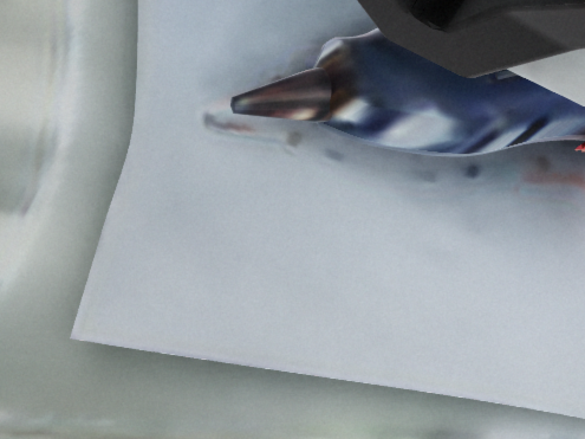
- Let me know the depth of the spot at (x=408, y=258). In inches, please. Tell me briefly.
- Looks like 7.9 in.
- Tell me how far it is between the spot at (x=408, y=258) and the spot at (x=463, y=148). In inches, please. Tell me briefly.
- Just about 0.9 in.
- What depth would a depth sensor at the camera report for the spot at (x=548, y=277)? In inches, please. Tell me briefly.
- Roughly 8.0 in.
- Estimate depth: the spot at (x=222, y=55). In inches, please. Answer in a sentence.
- It's about 8.2 in away.
- How far is it from the spot at (x=222, y=55) over to the spot at (x=548, y=277)? In inches, please. Tell me briefly.
- Roughly 3.0 in in a straight line.
- Please determine how far apart the spot at (x=450, y=104) and the spot at (x=281, y=251) are. In inches, please. Answer in a sentence.
- It's about 1.6 in.
